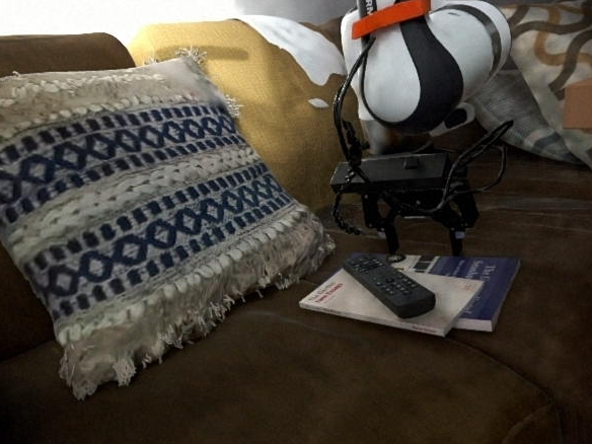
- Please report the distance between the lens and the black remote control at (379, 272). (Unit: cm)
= 63.9
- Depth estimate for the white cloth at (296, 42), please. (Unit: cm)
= 110.6
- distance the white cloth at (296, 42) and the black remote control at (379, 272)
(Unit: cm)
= 66.2
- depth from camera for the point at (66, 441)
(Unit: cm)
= 44.1
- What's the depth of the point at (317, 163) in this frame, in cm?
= 103.9
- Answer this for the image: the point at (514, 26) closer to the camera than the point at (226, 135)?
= no
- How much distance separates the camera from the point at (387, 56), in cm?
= 48.0
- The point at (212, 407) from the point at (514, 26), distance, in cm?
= 104.8
